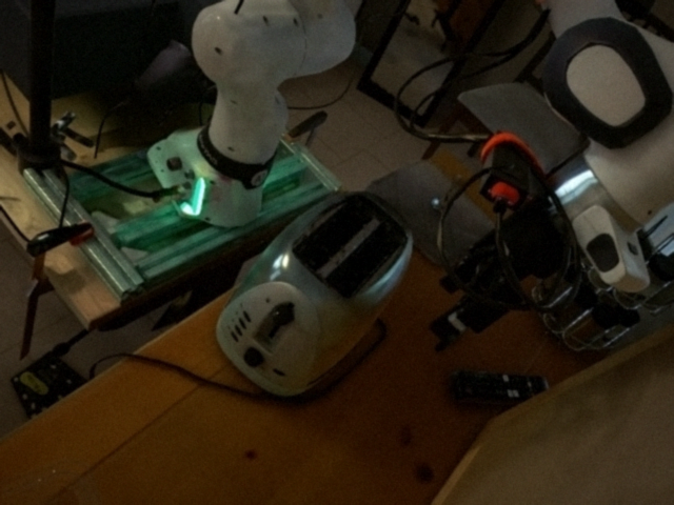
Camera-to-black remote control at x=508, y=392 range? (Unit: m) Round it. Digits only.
0.89
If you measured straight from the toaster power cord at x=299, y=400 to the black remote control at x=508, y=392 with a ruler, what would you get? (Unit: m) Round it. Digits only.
0.33
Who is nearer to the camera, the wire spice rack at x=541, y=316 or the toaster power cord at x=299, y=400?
toaster power cord
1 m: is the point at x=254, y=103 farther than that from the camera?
No.
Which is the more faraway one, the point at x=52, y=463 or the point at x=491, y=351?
point at x=491, y=351
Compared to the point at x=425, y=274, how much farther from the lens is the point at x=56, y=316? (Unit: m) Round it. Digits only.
0.63
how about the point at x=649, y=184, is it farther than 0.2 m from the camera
Yes.
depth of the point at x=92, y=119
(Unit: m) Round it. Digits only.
1.11
